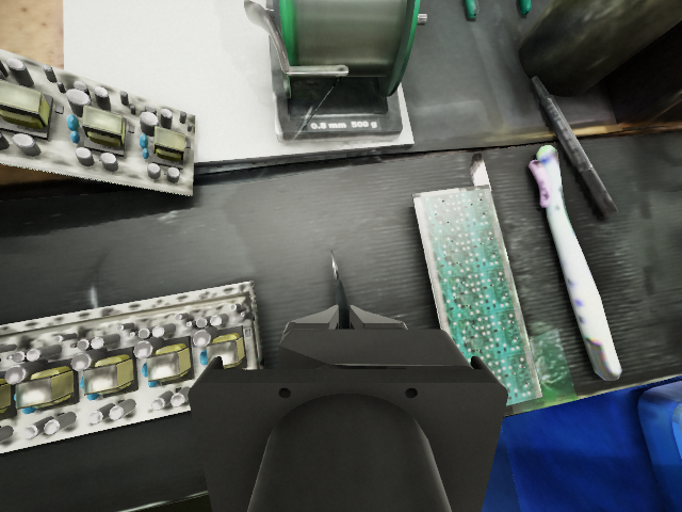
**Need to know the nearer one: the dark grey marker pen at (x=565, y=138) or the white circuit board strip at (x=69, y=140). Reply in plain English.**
The white circuit board strip.

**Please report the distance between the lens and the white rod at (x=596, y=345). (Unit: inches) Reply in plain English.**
8.0 in or so.

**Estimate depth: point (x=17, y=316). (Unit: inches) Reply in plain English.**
It's roughly 7.0 in from the lens.

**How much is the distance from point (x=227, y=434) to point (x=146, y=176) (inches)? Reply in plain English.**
About 6.9 in apart.

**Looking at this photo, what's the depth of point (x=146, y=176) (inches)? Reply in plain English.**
Close to 6.8 in.

